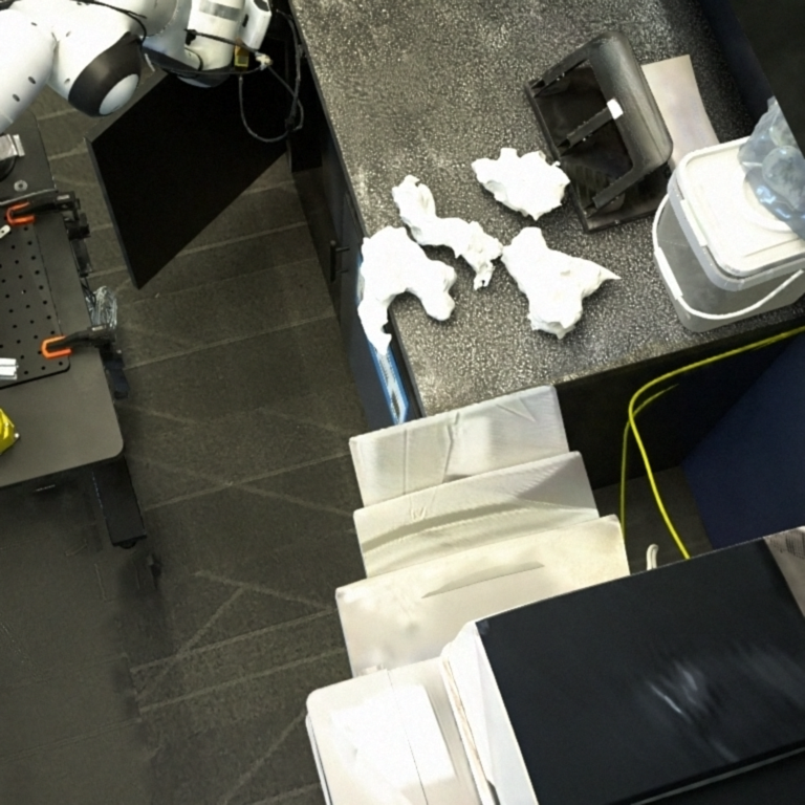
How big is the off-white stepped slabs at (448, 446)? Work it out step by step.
Actual span ~ 29.6 cm
Endpoints: (355, 472), (561, 417)
Span in the image = sqrt((561 - 355)**2 + (472 - 417)**2) = 213 px
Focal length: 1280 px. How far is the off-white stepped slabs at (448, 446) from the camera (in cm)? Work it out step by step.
Distance = focal length * actual span / span in the image = 1280 * 29.6 / 213 = 177.9 cm
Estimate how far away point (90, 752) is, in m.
2.469
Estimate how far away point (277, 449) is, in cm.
268.4
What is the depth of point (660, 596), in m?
1.409
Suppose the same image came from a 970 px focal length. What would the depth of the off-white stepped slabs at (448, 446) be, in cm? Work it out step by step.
Distance = focal length * actual span / span in the image = 970 * 29.6 / 213 = 134.8 cm
